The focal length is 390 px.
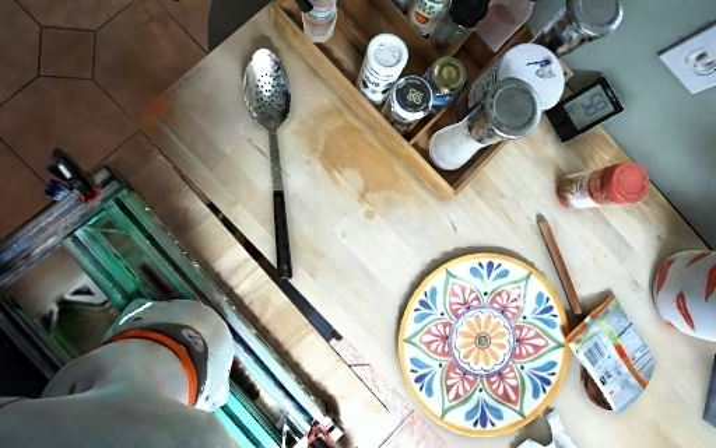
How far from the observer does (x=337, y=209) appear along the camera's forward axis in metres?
0.575

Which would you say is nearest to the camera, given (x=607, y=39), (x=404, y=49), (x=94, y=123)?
(x=404, y=49)

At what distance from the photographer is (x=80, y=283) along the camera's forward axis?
58.0 cm

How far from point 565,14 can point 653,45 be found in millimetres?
157

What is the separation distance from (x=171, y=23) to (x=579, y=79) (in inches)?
56.38

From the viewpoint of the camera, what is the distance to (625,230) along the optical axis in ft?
2.088

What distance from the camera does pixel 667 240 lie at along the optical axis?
64.6 centimetres

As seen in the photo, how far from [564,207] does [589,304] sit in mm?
158

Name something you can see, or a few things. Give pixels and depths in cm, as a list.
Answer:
- container (322, 14): 48.3 cm
- colourful patterned plate (512, 368): 59.3 cm
- digital thermometer (565, 118): 60.2 cm

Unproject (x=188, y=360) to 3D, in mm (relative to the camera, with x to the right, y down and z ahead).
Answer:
(-172, 138, 397)

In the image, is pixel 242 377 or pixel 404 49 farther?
pixel 242 377

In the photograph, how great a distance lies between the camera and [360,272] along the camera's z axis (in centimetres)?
57.5

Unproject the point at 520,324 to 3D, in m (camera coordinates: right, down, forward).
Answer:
(0.249, 0.153, 0.598)

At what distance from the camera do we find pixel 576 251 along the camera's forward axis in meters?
0.623

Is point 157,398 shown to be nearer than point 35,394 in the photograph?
Yes

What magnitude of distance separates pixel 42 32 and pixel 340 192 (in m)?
1.502

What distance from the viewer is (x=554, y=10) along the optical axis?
560mm

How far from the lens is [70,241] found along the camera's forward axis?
1.791 ft
